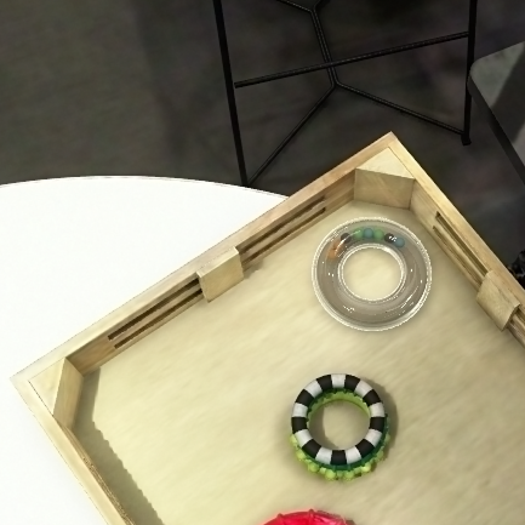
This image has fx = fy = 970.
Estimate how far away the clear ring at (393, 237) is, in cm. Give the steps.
Physical span ~ 8.4 cm
Edges: (329, 231), (413, 315)
Span in the image = sqrt((413 - 329)**2 + (315 - 231)**2) = 119 px
Distance from the camera = focal length * physical span / span in the image = 970 * 8.4 / 119 = 68.5 cm
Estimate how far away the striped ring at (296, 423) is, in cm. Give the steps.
Physical span ~ 6.0 cm
Edges: (290, 419), (384, 419)
Span in the image = 384 - 290 = 94 px
Distance from the camera = focal length * physical span / span in the image = 970 * 6.0 / 94 = 61.9 cm
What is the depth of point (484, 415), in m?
0.67
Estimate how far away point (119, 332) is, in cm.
63.5
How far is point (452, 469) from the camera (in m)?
0.65
